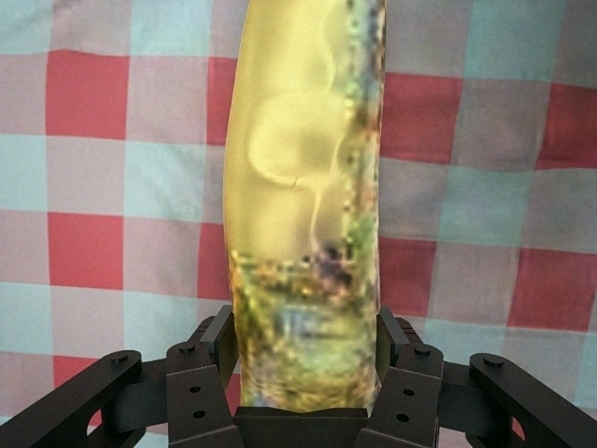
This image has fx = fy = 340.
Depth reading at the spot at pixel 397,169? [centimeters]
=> Around 17.0 cm.
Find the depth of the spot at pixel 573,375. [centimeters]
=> Around 17.9 cm.
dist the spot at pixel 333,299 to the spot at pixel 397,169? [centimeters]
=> Around 7.7 cm.
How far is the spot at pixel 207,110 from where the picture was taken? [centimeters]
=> Around 17.0 cm.
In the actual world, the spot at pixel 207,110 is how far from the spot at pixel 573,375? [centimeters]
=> Around 23.2 cm.
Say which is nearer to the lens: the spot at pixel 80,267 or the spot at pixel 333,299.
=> The spot at pixel 333,299.
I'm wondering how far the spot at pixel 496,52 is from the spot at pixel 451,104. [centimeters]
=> Around 3.0 cm.
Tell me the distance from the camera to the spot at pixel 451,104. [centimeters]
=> Around 16.5 cm.
